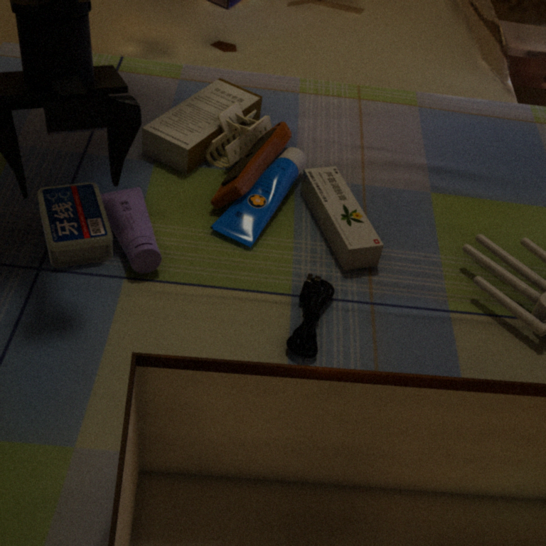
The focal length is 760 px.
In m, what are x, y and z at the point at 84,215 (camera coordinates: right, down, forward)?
(-0.171, -0.053, 0.687)

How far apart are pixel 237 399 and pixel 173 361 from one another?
0.173ft

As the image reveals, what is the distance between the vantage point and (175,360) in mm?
460

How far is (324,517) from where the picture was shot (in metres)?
0.527

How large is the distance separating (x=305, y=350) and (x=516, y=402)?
19.1 centimetres

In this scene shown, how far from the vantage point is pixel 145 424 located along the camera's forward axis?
0.502 m

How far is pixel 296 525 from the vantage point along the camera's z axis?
0.520m

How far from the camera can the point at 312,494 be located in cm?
53.9

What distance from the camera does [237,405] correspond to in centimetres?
48.9

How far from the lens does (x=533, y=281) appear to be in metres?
0.708

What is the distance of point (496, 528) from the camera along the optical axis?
1.761 ft

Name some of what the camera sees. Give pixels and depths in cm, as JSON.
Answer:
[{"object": "floss pick case", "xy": [75, 217], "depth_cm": 68.3}, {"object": "blue cream tube", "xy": [257, 207], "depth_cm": 74.8}, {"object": "white ointment carton", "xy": [349, 224], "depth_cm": 72.5}, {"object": "white wifi repeater", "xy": [515, 308], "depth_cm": 67.4}, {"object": "purple cream tube", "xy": [136, 246], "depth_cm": 66.4}, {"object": "orange utility knife", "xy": [251, 174], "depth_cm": 76.1}]

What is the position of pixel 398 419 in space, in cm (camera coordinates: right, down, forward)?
(8.3, 9.6, 49.8)

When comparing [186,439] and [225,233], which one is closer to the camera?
[186,439]

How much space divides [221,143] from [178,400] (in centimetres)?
41.2

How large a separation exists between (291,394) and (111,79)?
0.326 metres

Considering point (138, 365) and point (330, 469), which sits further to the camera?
point (330, 469)

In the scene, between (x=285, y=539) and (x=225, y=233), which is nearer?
(x=285, y=539)
